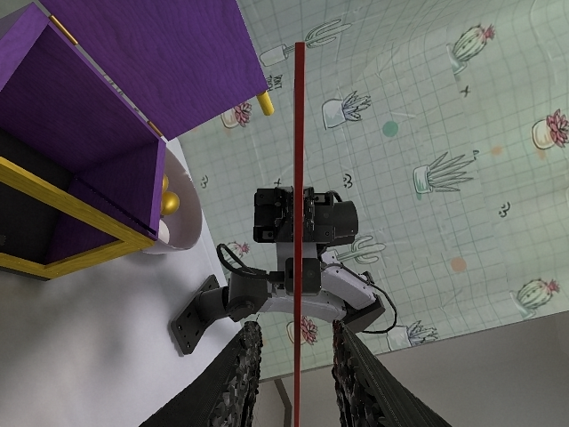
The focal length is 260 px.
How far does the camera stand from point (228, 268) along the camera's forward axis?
0.32m

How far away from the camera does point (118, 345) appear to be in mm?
354

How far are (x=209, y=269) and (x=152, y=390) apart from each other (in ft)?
0.99

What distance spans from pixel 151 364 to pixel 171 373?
4.9 centimetres

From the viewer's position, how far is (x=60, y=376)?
277 mm

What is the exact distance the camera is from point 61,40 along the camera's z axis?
0.23 m

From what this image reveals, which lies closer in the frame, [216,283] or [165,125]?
[165,125]

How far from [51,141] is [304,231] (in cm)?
32.5

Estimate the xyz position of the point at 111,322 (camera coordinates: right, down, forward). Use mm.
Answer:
(-238, 150, 355)

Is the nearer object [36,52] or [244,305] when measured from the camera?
[36,52]

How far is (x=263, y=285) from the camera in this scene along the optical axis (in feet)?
1.68

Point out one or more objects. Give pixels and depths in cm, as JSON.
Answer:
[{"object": "thin rectangular panel", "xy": [299, 118], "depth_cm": 6.4}]

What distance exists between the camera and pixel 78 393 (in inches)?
11.39

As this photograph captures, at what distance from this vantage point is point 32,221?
0.29m

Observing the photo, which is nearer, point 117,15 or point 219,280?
point 117,15

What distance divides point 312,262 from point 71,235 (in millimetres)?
279

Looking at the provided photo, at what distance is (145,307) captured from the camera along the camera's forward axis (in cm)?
42.1

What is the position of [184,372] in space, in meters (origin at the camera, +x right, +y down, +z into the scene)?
(-0.179, 0.283, 0.460)
